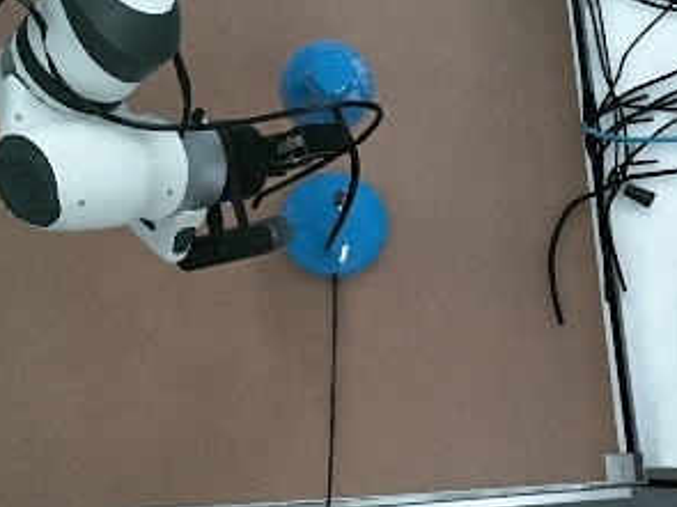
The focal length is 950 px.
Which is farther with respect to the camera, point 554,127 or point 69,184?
point 554,127

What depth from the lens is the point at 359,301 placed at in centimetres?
128.8

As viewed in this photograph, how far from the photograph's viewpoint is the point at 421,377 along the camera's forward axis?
4.153 ft

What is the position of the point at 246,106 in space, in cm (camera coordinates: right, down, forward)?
(-13.0, -20.8, 135.0)

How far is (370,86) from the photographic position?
3.556 ft

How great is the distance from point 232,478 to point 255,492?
0.035 m

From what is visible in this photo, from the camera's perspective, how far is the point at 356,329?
1.280m

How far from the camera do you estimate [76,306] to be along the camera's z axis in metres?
1.285

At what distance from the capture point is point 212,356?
127.1cm

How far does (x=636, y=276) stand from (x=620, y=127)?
21.3 cm

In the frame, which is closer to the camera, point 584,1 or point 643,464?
point 643,464

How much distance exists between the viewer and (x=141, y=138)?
0.739m

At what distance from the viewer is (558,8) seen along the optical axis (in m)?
1.385

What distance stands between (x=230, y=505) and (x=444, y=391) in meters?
0.319

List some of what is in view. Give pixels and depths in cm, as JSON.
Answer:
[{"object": "blue desk lamp", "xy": [329, 216], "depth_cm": 128.1}]

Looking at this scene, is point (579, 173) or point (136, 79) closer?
point (136, 79)

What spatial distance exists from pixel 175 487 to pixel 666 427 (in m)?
0.655

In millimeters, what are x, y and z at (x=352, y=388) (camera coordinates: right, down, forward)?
(18, 181, 1262)
